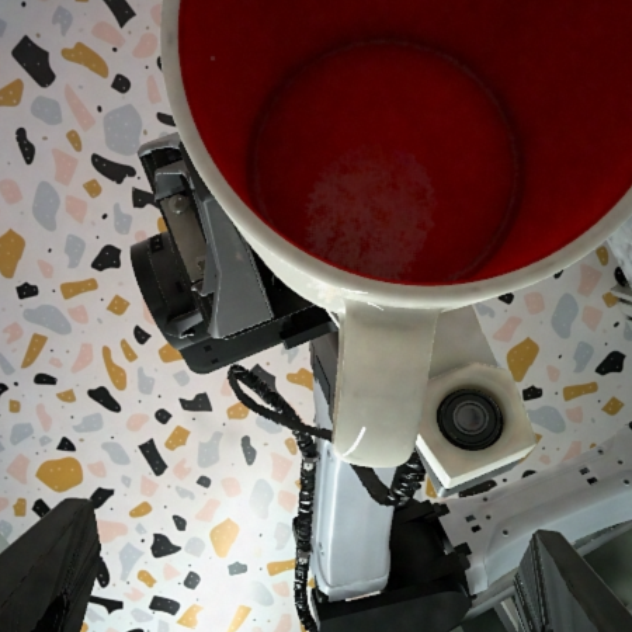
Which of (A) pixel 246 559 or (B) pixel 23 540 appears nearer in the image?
(B) pixel 23 540

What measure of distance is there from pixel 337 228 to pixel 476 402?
7.2 cm

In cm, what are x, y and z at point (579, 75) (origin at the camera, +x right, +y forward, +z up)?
(5.6, 12.6, 5.1)

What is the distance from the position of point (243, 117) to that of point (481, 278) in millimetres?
87

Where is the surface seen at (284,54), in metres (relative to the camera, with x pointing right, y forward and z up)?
(-0.008, 0.155, 0.068)

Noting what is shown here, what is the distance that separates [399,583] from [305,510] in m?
0.112

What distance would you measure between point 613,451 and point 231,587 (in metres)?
0.630

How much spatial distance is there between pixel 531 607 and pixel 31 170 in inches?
32.44

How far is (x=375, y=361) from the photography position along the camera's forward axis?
0.101 m

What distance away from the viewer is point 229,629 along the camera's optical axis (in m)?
0.924

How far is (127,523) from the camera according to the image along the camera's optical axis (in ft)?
2.927

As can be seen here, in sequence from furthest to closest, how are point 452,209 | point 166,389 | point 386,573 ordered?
point 166,389, point 386,573, point 452,209

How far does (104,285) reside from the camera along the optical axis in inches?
32.25

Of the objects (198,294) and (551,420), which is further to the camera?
(551,420)

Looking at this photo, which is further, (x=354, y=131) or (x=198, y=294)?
(x=198, y=294)

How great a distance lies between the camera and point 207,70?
112 mm

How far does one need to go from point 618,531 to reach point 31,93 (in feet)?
3.266

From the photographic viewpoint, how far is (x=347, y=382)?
0.341 ft

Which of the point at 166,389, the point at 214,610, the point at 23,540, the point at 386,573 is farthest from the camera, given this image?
the point at 214,610

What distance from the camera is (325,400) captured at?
36.1cm

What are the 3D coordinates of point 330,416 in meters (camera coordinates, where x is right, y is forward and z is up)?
(0.009, 0.350, -0.058)

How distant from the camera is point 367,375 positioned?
0.102 meters

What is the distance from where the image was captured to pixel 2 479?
87.7cm
